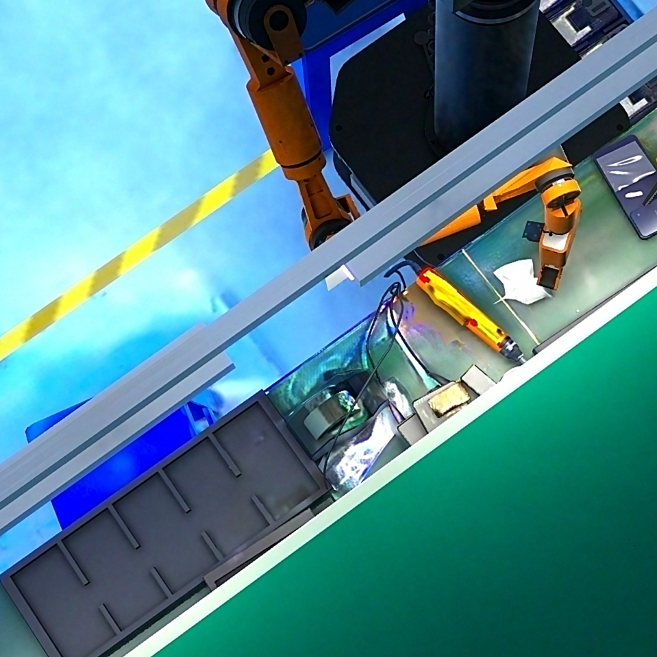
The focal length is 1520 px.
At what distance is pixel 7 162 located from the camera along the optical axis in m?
3.250

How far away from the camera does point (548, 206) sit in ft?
6.677

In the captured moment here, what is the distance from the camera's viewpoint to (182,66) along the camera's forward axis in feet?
10.754

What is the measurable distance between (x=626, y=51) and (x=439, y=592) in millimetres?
680

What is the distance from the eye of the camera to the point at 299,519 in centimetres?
227.3

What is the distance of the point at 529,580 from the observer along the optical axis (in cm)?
184.4

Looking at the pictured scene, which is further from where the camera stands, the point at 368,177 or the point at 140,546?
the point at 368,177

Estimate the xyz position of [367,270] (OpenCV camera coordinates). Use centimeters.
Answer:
(4.3, -6.4, 167.3)

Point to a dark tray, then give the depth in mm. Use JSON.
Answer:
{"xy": [55, 584], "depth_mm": 2289}

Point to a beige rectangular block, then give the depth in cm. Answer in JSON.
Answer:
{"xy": [454, 394], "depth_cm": 223.0}

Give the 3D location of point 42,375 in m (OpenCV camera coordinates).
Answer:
(-0.590, 0.096, 3.128)

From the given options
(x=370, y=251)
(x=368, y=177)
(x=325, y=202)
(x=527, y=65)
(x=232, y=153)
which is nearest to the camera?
(x=370, y=251)

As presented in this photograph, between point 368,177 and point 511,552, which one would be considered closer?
point 511,552

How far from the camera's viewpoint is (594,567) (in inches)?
72.54

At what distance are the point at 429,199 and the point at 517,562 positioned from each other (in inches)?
19.21

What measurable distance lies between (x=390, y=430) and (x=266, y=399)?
0.638ft

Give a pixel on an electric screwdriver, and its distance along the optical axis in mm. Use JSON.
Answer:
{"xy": [467, 310], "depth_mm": 2330}

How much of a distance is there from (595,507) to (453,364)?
20.82 inches

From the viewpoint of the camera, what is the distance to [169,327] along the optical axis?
3135mm

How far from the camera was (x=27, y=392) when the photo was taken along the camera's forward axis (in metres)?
3.122
